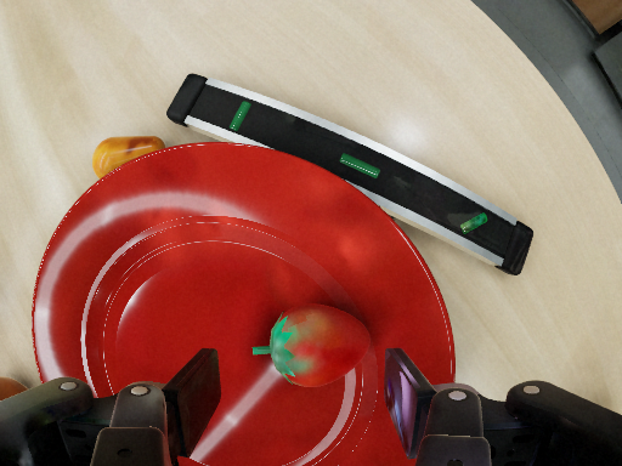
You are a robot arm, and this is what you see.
Lateral offset, tool tip to the spirit level @ [463, 228]?
[A] right 8.8 cm
[B] left 8.8 cm
=> A
Fingertips to the red strawberry @ [321, 350]: how far? Report lengths in cm.
=> 1.8 cm
Is the pointing axis of your fingers within 3 cm of the spot at pixel [307, 427]?
[A] No
[B] Yes
=> A
Which way is the spot at pixel [175, 54] from the gripper, left or right?
[A] left
[B] right
=> A
Quick one: depth of the spirit level @ [463, 228]?
[A] 26.7 cm
[B] 9.5 cm
[C] 15.9 cm
[D] 44.7 cm
=> C
What movement along the gripper's own three axes takes its tips to the spot at pixel [317, 1]?
[A] right 0.8 cm, up 21.3 cm, forward 6.2 cm
[B] right 0.8 cm, down 21.3 cm, forward 6.2 cm
=> A
